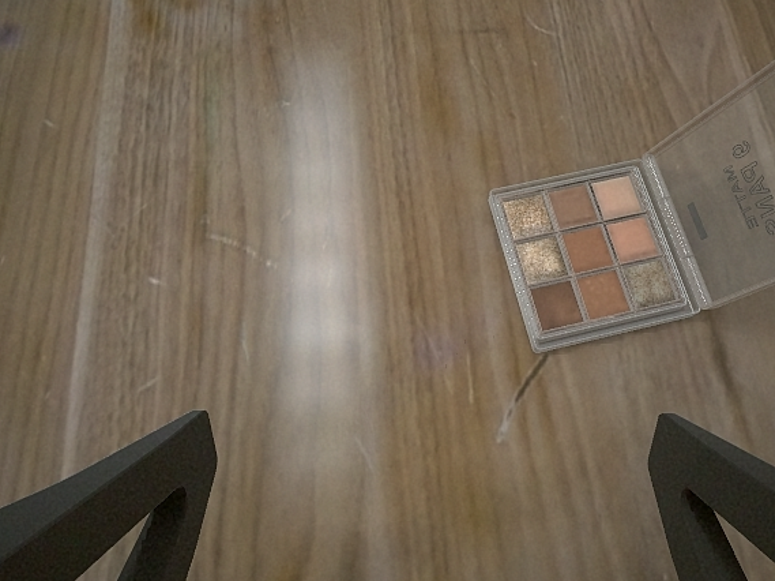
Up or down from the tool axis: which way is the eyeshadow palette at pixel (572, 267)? down
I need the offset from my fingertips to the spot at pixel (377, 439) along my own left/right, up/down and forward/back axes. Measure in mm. left: 20 / down: 63 / forward: 69
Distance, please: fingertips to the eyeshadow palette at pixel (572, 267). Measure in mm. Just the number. 124
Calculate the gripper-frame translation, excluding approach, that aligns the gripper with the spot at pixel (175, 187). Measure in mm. left: 106 / up: 9
